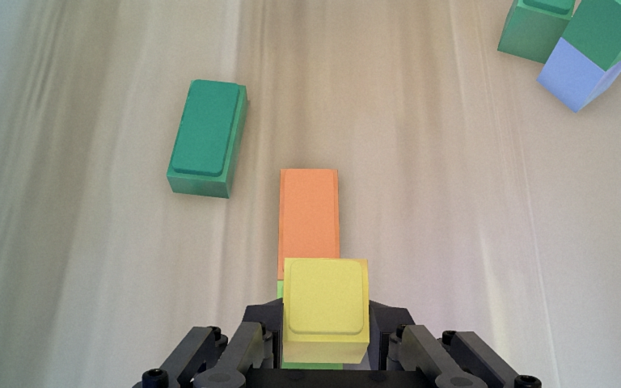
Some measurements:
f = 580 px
Q: Is the width of the dark green flat brick at 200,132 above 2.1 inches?
A: no
Q: please estimate depth for the yellow square brick at 340,319
[inches]
A: 8.0 inches
Q: If you stretched a string from the dark green flat brick at 200,132 straight to the yellow square brick at 340,319, how long would it be? [inches]
A: 5.8 inches
Q: What is the maximum extent of the dark green flat brick at 200,132? [inches]
A: 2.6 inches
Q: Guess how far the dark green flat brick at 200,132 is from the lens. [inches]
A: 12.2 inches
